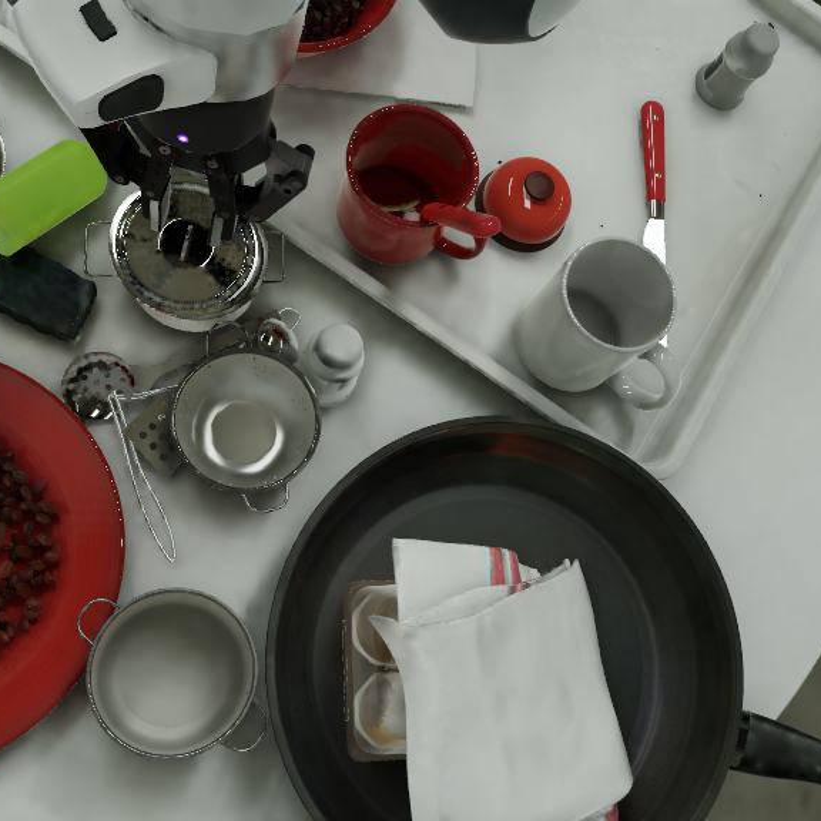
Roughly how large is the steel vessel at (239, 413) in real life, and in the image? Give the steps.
Physical span ≈ 9.6 cm
Edges: (181, 381), (313, 455)
Span in the image = √((313 - 181)² + (455 - 381)²) = 151 px
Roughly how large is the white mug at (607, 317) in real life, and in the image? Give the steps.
Physical span ≈ 11.2 cm
Edges: (590, 389), (627, 238)
Span in the image = √((627 - 590)² + (389 - 238)²) = 155 px
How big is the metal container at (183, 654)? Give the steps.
Physical span ≈ 9.5 cm
Edges: (159, 588), (186, 758)
Span in the image = √((186 - 159)² + (758 - 588)²) = 172 px
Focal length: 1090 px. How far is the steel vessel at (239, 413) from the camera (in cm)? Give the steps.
Distance from the camera = focal length · physical span / span in the image = 1090 · 9.6 / 151 = 69.3 cm
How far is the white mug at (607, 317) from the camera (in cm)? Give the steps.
Distance from the camera = focal length · physical span / span in the image = 1090 · 11.2 / 155 = 78.8 cm
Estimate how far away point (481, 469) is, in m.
0.751
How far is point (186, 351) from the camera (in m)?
0.730
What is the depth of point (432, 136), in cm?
75.0
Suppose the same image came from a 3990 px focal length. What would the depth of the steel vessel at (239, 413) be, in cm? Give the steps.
Distance from the camera = focal length · physical span / span in the image = 3990 · 9.6 / 151 = 253.7 cm
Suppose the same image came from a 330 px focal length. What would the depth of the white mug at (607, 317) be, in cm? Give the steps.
Distance from the camera = focal length · physical span / span in the image = 330 · 11.2 / 155 = 23.8 cm
